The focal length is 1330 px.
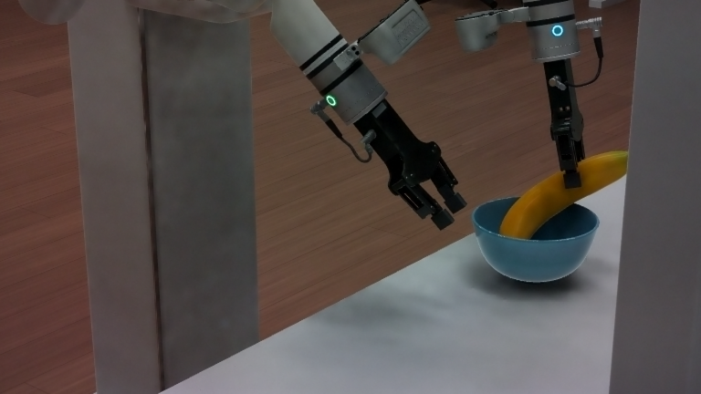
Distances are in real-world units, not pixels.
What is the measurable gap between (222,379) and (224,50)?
0.617 m

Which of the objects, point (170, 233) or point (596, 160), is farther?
point (170, 233)

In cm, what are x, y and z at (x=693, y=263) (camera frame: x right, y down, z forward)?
(17.1, 3.3, 66.4)

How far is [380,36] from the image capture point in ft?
4.429

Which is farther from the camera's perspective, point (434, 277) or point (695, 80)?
point (434, 277)

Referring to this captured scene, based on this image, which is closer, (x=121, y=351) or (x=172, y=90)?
(x=172, y=90)

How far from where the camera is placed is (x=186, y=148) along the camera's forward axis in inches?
71.26

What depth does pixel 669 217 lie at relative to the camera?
666 millimetres

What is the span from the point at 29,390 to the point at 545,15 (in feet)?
5.699

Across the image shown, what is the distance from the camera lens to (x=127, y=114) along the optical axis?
1.774 m

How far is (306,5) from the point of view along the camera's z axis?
1405 mm

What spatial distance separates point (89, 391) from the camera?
2.866m

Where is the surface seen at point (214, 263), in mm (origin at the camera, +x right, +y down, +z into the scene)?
(-195, 95, 1905)

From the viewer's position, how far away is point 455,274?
1600 mm

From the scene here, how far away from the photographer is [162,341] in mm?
1863

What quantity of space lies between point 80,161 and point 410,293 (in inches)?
22.44

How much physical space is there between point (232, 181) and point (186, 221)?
99mm
